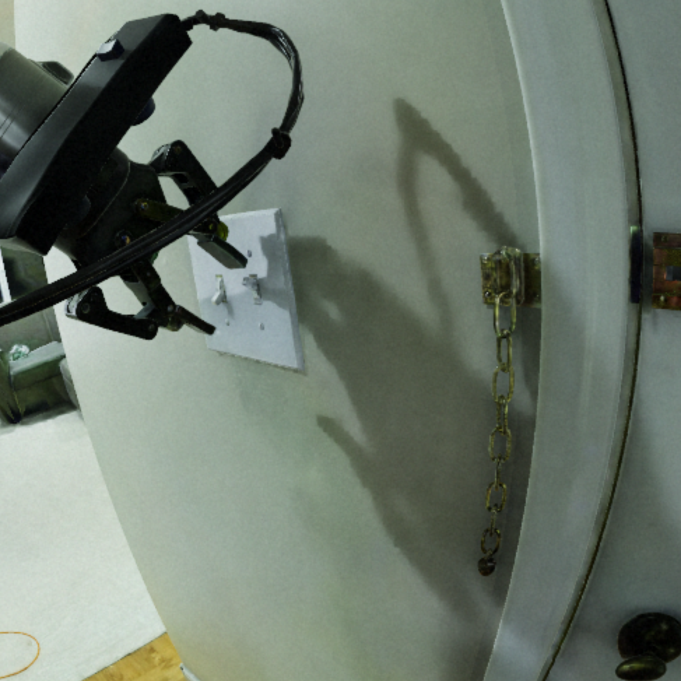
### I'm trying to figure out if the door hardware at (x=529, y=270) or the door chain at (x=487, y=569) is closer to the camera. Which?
door hardware

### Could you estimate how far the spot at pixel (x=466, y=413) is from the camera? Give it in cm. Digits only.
27.7

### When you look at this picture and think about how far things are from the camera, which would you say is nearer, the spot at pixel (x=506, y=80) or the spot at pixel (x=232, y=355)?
spot at pixel (x=506, y=80)

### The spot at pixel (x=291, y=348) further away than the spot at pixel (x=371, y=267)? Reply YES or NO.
YES

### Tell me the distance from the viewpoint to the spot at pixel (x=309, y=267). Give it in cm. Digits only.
32.3

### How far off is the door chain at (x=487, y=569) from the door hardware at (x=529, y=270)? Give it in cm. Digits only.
19.4

